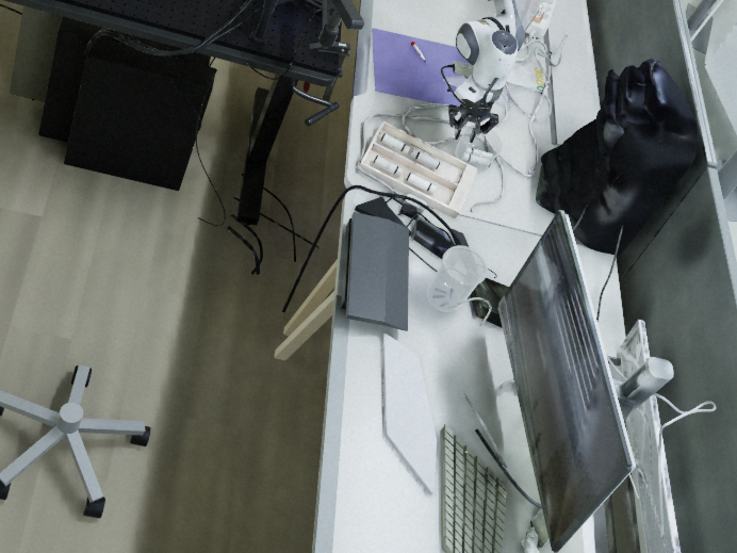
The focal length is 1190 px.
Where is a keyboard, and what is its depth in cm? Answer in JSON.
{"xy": [474, 529], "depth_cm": 244.2}
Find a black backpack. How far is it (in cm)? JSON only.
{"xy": [622, 185], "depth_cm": 298.4}
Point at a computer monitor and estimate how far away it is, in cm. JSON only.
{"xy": [561, 421], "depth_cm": 239.7}
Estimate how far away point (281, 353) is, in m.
3.405
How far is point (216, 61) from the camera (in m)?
4.146
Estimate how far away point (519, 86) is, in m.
3.485
